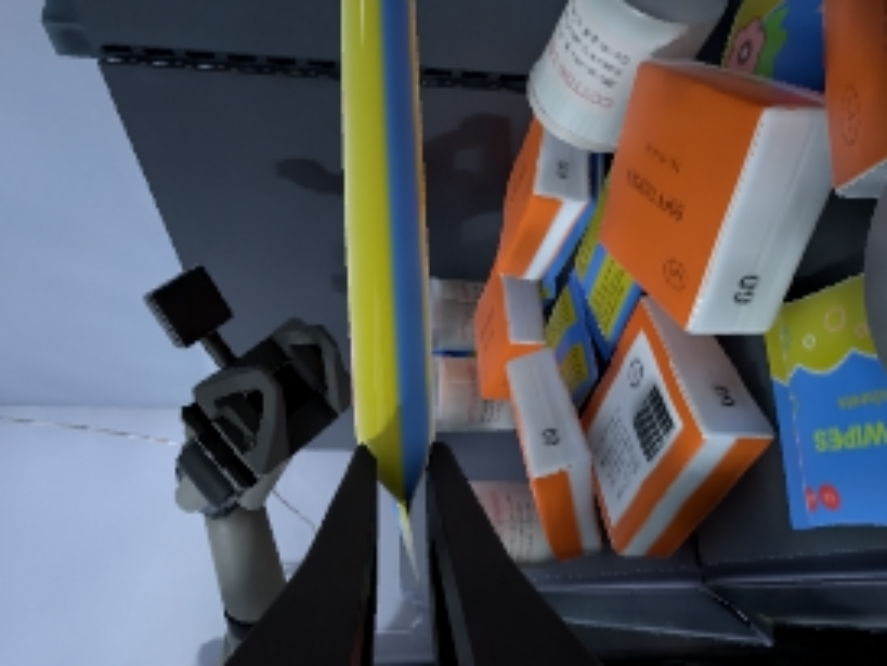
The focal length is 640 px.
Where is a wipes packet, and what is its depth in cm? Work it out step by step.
Location: (388, 255)
Opposite edges: (344, 199), (425, 195)
Apparent size = √((425 − 344)² + (199 − 195)²) = 81 px
Actual size ≈ 1.4 cm
Depth = focal length × actual size ÷ apparent size = 640 × 1.4 ÷ 81 = 11.1 cm
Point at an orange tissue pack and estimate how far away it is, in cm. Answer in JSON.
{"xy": [560, 498], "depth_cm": 37.8}
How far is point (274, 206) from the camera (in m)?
0.549
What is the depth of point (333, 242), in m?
0.607
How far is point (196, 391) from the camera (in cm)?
37.5
